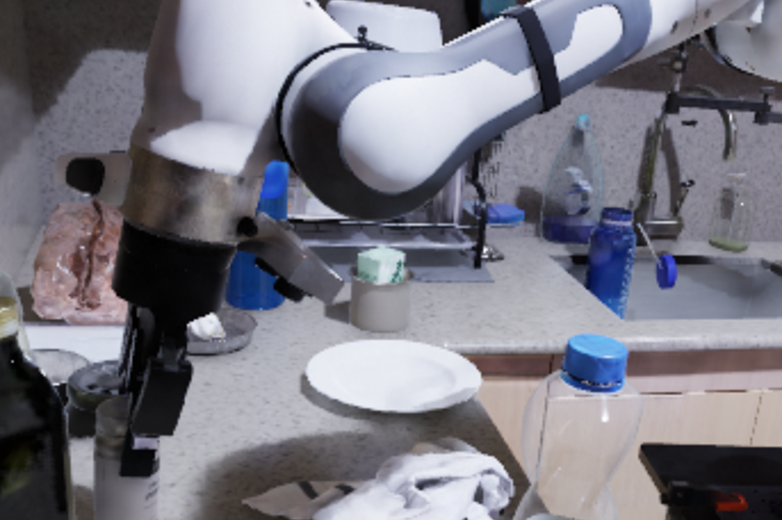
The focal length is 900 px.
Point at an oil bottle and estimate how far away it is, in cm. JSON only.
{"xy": [575, 489], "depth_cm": 56.4}
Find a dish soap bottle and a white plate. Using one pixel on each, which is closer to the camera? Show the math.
Dish soap bottle: at (559, 222), depth: about 190.7 cm
White plate: at (365, 379), depth: about 116.0 cm
Compare the depths: 116.0 < 190.7
Closer: white plate
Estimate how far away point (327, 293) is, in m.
0.619
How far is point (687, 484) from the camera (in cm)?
108.4
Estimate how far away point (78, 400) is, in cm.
92.9
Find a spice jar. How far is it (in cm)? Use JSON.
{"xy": [124, 509], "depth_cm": 64.8}
